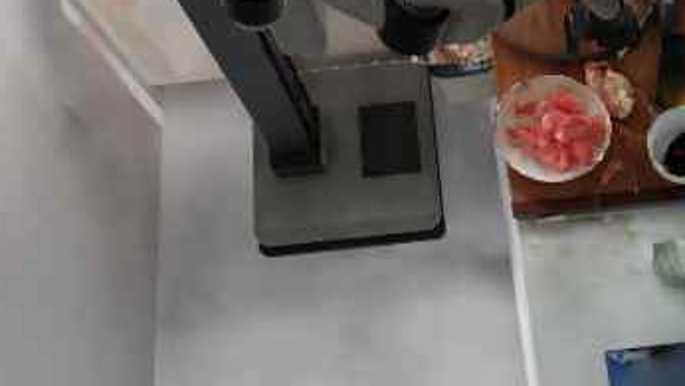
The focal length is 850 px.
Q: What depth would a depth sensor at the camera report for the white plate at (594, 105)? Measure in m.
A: 1.42
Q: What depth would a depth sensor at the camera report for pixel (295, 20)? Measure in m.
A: 1.48
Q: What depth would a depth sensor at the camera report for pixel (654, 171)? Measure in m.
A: 1.39
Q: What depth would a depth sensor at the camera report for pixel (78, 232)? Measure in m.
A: 1.95
